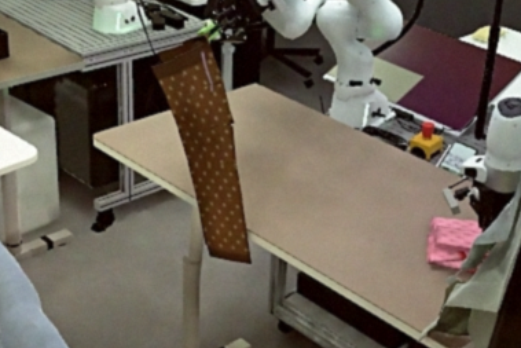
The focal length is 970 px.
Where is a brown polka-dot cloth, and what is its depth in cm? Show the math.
Location: (220, 222)
Endpoints: (178, 45), (244, 262)
Apparent span = sqrt((244 - 178)^2 + (262 - 45)^2) = 227 px
Real span ≈ 52.0 cm
Distance from the camera = focal length * real span / apparent span = 970 * 52.0 / 227 = 222.2 cm
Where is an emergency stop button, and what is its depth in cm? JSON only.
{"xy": [424, 139], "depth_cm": 286.8}
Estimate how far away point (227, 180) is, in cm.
214.7
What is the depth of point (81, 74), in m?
3.667
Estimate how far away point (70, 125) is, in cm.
375.4
